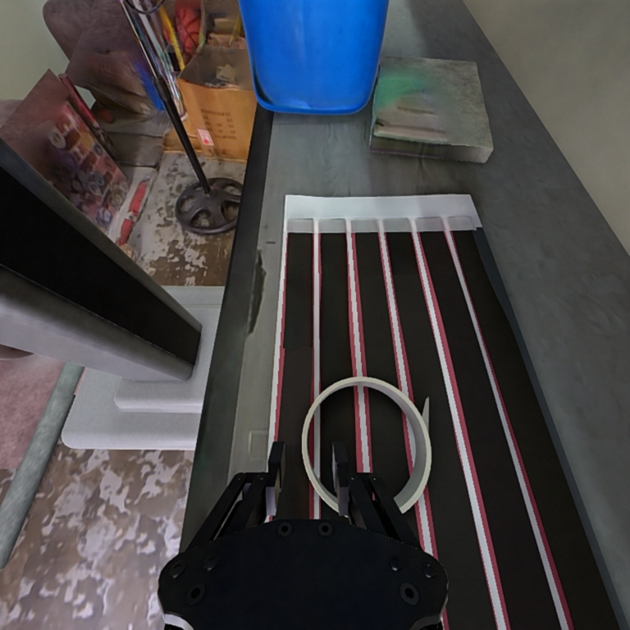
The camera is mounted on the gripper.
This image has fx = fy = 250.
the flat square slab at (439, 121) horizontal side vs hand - right
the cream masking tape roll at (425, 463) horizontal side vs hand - right
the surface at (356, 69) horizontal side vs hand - right
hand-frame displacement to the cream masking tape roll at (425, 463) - 74 mm to the right, then 12 mm down, then 8 mm forward
